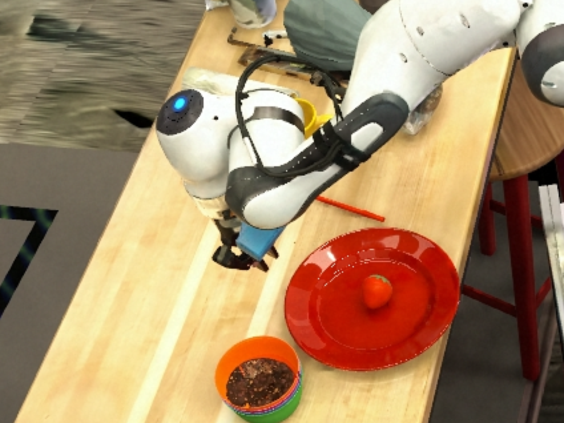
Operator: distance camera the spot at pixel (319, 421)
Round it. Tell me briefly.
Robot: About 1.7 meters.
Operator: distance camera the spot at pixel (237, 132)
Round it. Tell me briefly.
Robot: About 1.5 meters.
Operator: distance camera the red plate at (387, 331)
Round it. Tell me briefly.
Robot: About 1.8 meters.
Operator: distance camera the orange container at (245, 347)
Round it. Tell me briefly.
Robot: About 1.7 meters.
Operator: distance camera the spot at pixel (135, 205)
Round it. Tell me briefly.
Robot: About 2.1 meters.
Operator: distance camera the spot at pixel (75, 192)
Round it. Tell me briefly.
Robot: About 3.6 meters.
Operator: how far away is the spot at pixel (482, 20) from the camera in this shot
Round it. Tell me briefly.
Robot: 1.3 meters, roughly.
